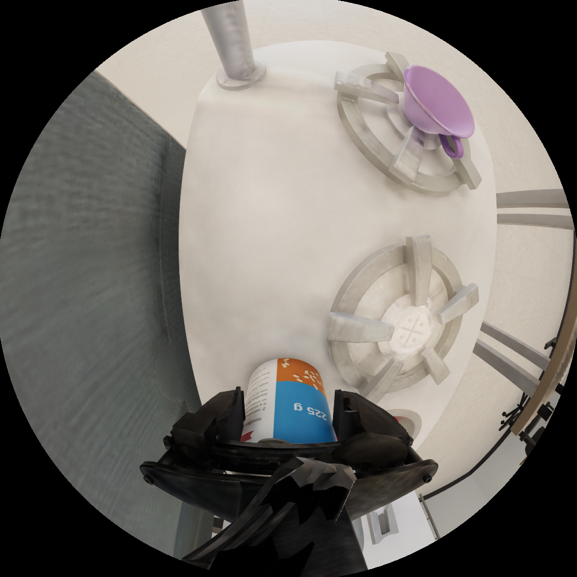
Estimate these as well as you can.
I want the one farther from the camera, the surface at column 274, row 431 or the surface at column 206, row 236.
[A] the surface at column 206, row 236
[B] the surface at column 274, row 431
A
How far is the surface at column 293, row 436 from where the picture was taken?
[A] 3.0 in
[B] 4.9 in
A
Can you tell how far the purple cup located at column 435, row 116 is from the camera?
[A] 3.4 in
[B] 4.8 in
A
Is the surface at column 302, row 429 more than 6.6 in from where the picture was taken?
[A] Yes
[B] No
B
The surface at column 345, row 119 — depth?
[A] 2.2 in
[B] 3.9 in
B
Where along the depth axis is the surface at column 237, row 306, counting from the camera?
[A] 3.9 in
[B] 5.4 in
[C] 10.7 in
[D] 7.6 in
B
